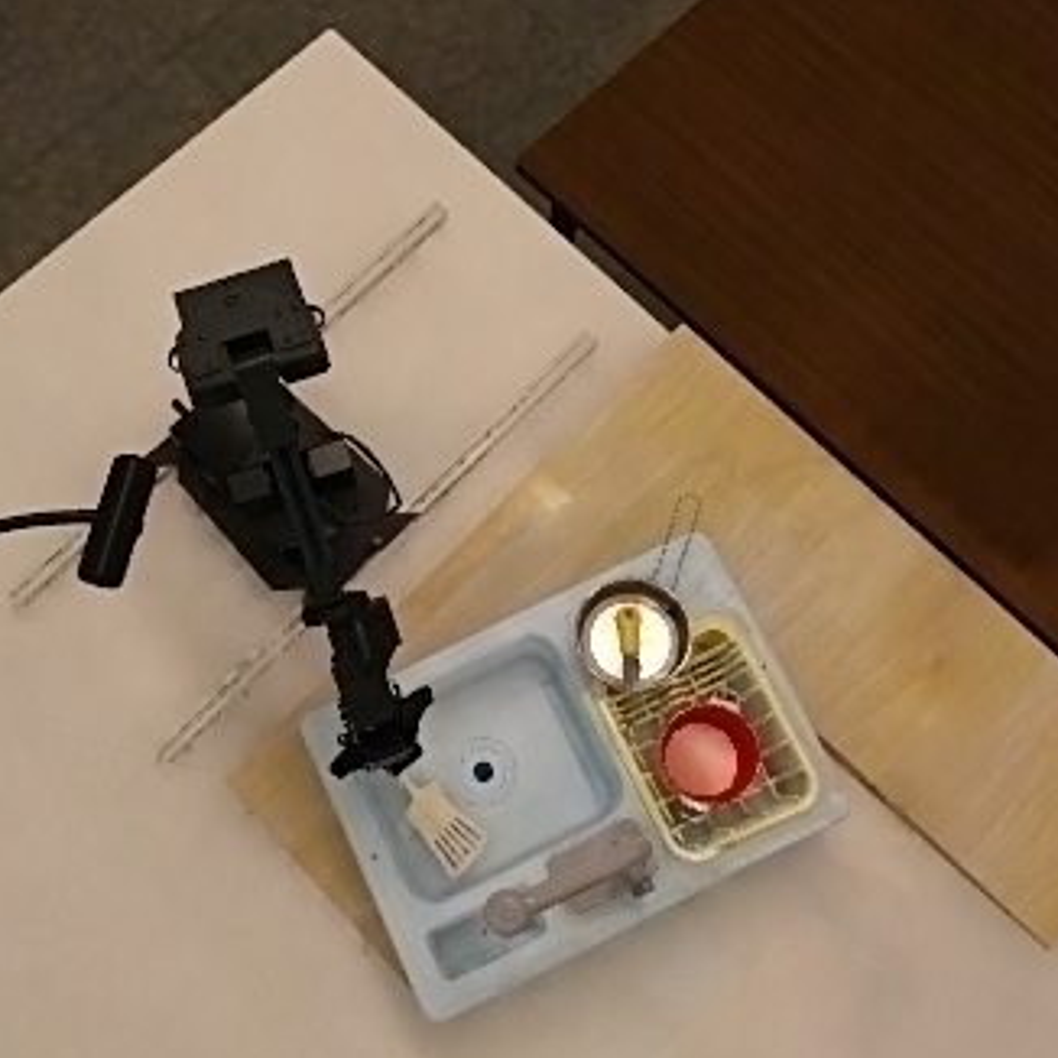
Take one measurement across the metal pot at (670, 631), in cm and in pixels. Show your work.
Physical size ~ 9.9 cm
Opposite edges: (578, 650), (688, 616)
Apparent size = sqrt((688 - 578)**2 + (650 - 616)**2) = 115 px
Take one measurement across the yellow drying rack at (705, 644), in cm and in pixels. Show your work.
Physical size ~ 14.3 cm
Opposite edges: (629, 775), (778, 701)
Apparent size = sqrt((778 - 629)**2 + (775 - 701)**2) = 166 px
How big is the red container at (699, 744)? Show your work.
Physical size ~ 9.0 cm
Opposite edges: (686, 707), (727, 801)
Apparent size = sqrt((727 - 686)**2 + (801 - 707)**2) = 103 px
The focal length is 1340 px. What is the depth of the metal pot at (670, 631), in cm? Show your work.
Depth = focal length * physical size / apparent size = 1340 * 9.9 / 115 = 115.4 cm
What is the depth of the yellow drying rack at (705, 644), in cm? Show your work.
Depth = focal length * physical size / apparent size = 1340 * 14.3 / 166 = 115.4 cm
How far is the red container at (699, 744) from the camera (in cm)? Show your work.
Depth = focal length * physical size / apparent size = 1340 * 9.0 / 103 = 117.1 cm
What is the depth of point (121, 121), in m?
2.28
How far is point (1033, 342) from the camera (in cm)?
136.7
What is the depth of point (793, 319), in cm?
137.7
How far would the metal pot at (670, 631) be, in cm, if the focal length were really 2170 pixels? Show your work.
Depth = focal length * physical size / apparent size = 2170 * 9.9 / 115 = 186.8 cm
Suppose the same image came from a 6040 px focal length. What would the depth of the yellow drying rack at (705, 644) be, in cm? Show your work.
Depth = focal length * physical size / apparent size = 6040 * 14.3 / 166 = 520.3 cm
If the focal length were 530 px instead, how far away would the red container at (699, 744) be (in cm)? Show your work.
Depth = focal length * physical size / apparent size = 530 * 9.0 / 103 = 46.3 cm
